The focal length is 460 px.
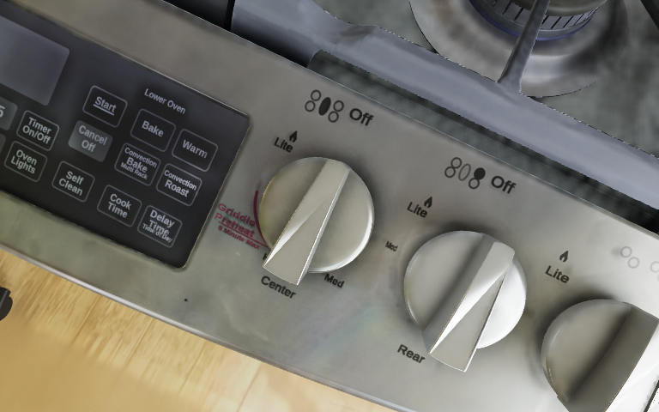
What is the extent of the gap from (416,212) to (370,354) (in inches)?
2.77

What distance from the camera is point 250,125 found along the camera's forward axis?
21.4 cm

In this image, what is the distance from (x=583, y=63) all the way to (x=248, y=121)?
220mm

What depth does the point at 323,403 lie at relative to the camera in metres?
1.041

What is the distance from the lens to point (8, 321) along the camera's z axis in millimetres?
1046

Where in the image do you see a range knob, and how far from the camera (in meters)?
(467, 311), 0.174 meters

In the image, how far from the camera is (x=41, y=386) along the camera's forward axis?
101.5cm

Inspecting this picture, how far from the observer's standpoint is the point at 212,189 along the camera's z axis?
0.222 meters

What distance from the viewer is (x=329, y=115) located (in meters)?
0.210

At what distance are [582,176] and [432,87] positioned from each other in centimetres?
13.2

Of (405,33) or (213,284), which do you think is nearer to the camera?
(213,284)

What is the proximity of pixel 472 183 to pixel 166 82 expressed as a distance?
0.153 metres

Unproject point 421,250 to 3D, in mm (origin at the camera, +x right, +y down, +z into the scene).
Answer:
(40, 19, 196)

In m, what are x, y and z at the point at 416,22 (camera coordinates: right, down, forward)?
(0.057, -0.120, 0.298)

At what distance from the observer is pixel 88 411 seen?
1.008 metres

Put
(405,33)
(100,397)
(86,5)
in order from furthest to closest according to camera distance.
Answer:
(100,397) > (405,33) > (86,5)

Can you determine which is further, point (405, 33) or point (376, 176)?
point (405, 33)

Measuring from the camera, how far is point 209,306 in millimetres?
221
